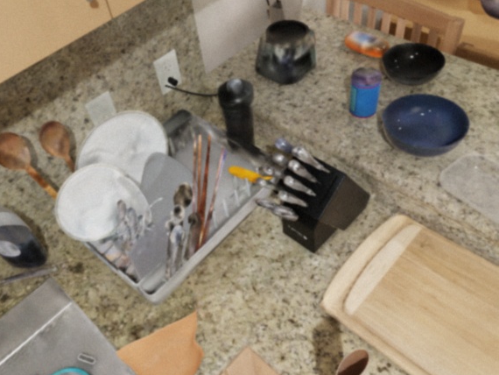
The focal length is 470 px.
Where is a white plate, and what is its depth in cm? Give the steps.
Pixel: (80, 215)
Edges: (83, 240), (95, 163)
Apparent span = sqrt((95 - 83)^2 + (240 - 163)^2) = 78 px
Actual span: about 18.9 cm
Distance from the camera = focal length * actual span / apparent span = 470 * 18.9 / 78 = 113.9 cm
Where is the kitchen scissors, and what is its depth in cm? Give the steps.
Pixel: (284, 211)
Edges: (254, 201), (298, 217)
Apparent span = sqrt((298 - 254)^2 + (217 - 201)^2) = 47 px
Actual span: about 9.9 cm
Distance from the camera = focal length * actual span / apparent span = 470 * 9.9 / 47 = 99.0 cm
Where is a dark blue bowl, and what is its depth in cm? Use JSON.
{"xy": [439, 122], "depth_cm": 114.4}
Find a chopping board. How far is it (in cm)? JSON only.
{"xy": [459, 347], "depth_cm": 88.6}
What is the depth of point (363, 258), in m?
1.056
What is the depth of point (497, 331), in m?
0.896
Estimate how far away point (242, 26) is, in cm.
146.5
